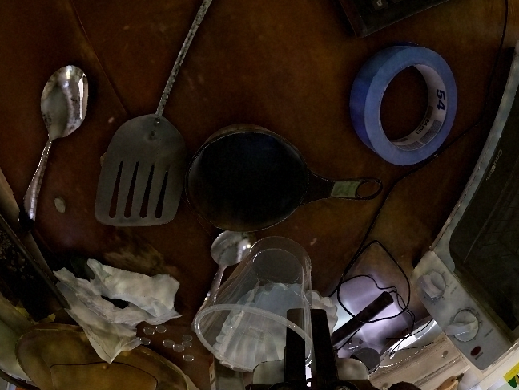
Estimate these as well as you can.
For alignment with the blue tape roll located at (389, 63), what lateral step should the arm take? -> 2.8 inches right
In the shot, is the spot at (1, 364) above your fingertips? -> nope
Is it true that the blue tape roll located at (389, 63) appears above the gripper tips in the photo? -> yep
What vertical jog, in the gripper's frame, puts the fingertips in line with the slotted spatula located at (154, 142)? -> 2.4 inches up
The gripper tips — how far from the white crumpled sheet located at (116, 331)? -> 12.7 inches
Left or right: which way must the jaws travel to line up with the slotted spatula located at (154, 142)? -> left
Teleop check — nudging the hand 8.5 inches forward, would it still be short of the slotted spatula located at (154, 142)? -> nope
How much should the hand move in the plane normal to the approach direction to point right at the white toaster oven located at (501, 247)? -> 8.8 inches right, 1.9 inches down
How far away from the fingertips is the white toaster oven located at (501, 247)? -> 9.8 inches
